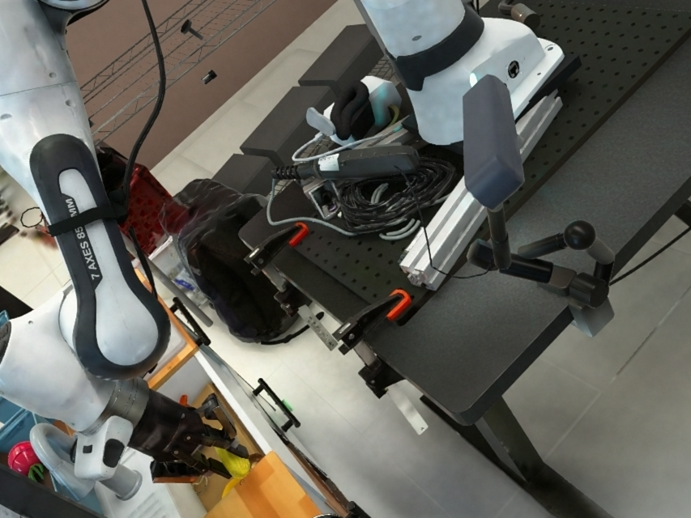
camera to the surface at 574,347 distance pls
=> about 155.1 cm
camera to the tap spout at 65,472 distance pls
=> about 92.3 cm
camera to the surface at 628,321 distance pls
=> about 152.9 cm
